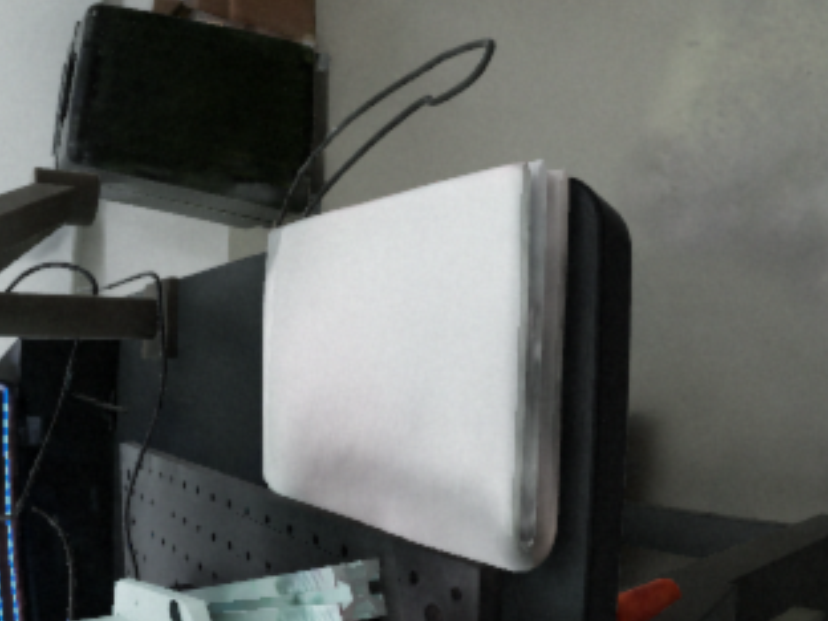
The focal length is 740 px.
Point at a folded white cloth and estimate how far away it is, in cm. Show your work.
Pixel: (410, 356)
Edge pixels: (406, 538), (418, 188)
Apparent span = √((418 − 406)² + (538 − 188)²) = 350 px
True span ≈ 12.5 cm
Depth = focal length × true span / apparent span = 740 × 12.5 / 350 = 26.4 cm
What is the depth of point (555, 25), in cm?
121.4
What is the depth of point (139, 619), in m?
0.398
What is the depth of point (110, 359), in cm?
63.0
